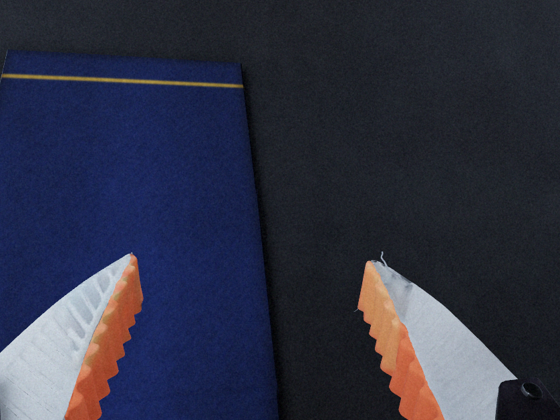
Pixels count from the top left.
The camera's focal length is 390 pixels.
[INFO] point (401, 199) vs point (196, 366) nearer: Point (196, 366)
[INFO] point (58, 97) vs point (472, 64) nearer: Point (58, 97)
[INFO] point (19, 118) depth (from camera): 0.17m
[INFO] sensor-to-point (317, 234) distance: 0.19m
